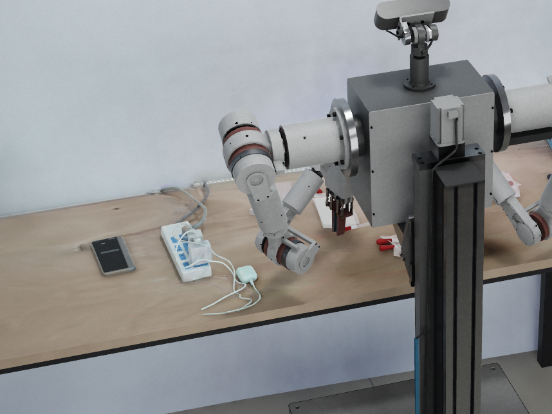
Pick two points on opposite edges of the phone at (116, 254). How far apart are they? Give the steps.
Physical size ≈ 8.5 cm
Endpoints: (97, 262), (128, 250)
Size in the image = √((128 - 97)² + (262 - 250)²) = 33 px
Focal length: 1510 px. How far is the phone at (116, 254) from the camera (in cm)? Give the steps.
Distance = focal length · physical size / size in the image = 1510 · 8.5 / 33 = 388.9 cm
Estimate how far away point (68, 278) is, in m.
3.646
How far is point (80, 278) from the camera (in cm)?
364.4
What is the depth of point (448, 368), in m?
3.153
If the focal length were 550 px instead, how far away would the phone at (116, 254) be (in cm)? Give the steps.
Distance = focal length · physical size / size in the image = 550 · 8.5 / 33 = 141.7 cm
